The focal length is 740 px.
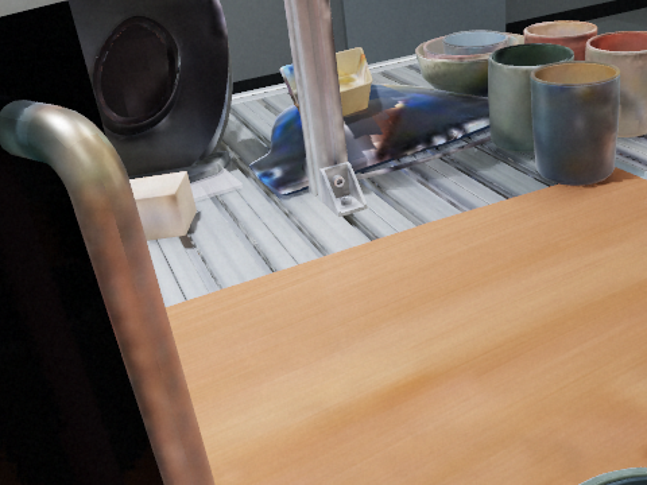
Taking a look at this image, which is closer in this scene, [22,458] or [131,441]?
[22,458]

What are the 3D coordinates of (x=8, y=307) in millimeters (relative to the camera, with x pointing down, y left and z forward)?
(17, 80, 192)

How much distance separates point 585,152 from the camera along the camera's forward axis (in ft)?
2.027

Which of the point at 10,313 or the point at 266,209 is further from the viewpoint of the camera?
the point at 266,209

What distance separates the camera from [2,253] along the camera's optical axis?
0.616 feet

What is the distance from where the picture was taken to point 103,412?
22.3 cm

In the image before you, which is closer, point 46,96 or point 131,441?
point 46,96

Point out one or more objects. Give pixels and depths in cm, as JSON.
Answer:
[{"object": "bowl", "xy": [473, 78], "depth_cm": 81.6}, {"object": "beige cup", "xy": [640, 54], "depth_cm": 67.6}, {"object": "dark blue cup", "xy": [580, 154], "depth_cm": 61.9}]

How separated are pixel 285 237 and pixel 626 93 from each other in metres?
0.361

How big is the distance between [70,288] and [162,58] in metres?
0.602

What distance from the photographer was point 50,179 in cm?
19.4

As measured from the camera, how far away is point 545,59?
73.7cm

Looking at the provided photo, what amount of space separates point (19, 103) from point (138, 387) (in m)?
0.077

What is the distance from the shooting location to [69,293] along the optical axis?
0.206 meters

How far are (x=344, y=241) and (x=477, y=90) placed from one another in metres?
0.327

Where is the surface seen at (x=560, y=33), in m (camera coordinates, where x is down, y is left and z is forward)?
(-0.237, -0.267, 0.819)

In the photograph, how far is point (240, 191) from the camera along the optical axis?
71.9cm

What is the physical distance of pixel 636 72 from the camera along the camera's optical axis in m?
0.685
